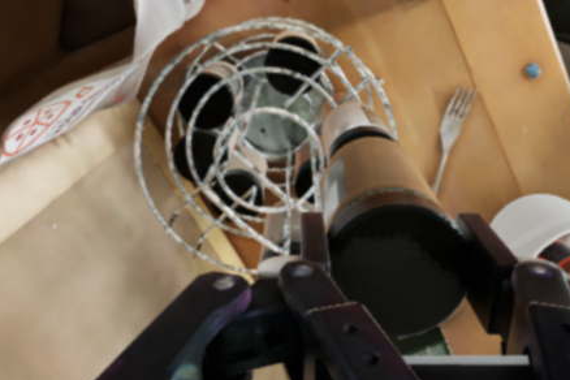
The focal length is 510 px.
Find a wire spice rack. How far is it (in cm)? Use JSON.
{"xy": [275, 132], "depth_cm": 50.7}
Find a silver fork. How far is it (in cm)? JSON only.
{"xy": [447, 135], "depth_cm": 52.1}
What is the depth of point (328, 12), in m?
0.480
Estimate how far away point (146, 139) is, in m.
0.481
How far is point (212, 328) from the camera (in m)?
0.105
